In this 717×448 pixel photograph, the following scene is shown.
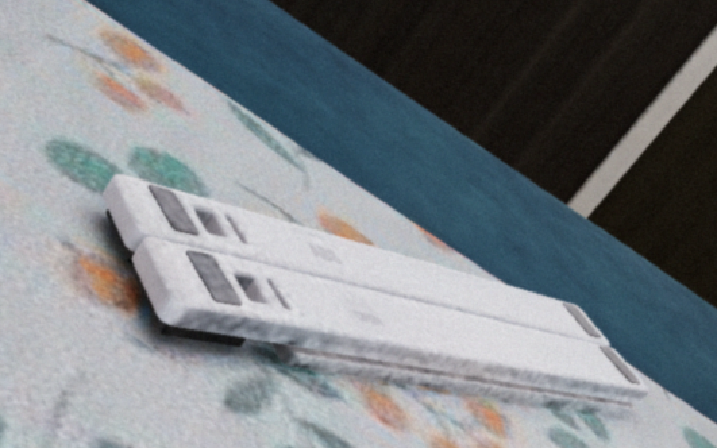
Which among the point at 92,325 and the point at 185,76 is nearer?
the point at 92,325

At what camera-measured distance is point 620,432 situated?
0.466m

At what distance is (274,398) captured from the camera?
1.043ft

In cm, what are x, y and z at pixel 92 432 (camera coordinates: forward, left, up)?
(25.8, 6.2, -4.9)

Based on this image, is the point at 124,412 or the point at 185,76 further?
the point at 185,76

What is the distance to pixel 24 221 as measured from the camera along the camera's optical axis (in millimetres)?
314

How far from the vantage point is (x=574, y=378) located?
0.437 m

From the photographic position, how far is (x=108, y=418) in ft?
0.870

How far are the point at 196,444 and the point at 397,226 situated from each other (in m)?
0.241

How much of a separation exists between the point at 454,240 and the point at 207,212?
216 mm

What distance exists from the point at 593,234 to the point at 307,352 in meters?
0.448

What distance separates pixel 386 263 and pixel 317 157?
0.407 ft

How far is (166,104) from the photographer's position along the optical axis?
451mm

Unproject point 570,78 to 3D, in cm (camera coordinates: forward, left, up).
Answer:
(124.5, -24.4, 16.7)

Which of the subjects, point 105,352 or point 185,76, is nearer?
point 105,352

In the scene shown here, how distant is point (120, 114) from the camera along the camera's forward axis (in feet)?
1.364

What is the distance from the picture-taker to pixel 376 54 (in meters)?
1.166
